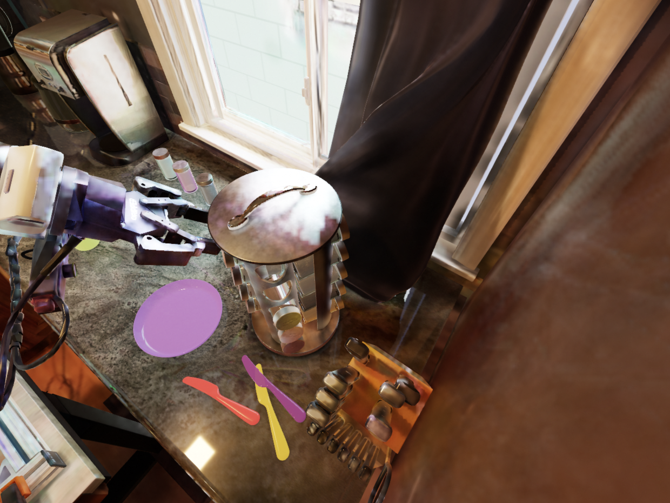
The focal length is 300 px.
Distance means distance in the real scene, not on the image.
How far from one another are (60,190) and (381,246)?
18.85 inches

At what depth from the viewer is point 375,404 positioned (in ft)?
1.234

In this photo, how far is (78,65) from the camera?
0.789m

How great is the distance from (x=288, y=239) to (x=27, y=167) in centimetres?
24.2

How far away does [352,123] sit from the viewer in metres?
0.574

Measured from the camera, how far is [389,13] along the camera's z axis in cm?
43.4

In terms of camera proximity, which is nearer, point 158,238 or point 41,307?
point 41,307

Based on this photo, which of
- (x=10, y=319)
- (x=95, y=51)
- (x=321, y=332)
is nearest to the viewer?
(x=10, y=319)

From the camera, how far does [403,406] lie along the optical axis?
15.24 inches

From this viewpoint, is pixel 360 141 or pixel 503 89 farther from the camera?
pixel 360 141

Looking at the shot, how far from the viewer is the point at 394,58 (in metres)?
0.456

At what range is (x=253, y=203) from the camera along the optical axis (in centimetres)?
38.6

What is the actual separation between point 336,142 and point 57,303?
50.5 cm

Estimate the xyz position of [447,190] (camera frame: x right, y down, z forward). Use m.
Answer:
(0.168, -0.092, 0.449)

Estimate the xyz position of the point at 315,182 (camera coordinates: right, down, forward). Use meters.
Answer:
(-0.029, -0.104, 0.449)

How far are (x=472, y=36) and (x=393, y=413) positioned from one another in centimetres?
46.9

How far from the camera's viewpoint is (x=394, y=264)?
0.590m
